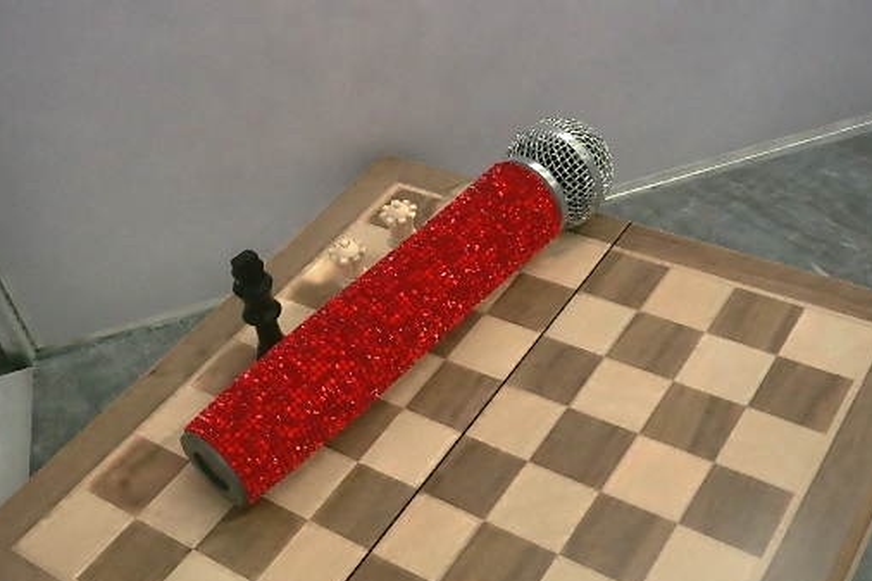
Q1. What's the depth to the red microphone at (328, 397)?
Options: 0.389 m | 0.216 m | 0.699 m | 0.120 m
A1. 0.389 m

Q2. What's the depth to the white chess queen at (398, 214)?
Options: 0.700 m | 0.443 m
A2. 0.443 m

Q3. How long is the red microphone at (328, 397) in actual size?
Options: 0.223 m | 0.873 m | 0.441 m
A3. 0.223 m

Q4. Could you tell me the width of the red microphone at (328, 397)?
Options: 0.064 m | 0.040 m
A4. 0.040 m

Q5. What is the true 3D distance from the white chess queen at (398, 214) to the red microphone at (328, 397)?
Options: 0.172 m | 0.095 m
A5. 0.095 m

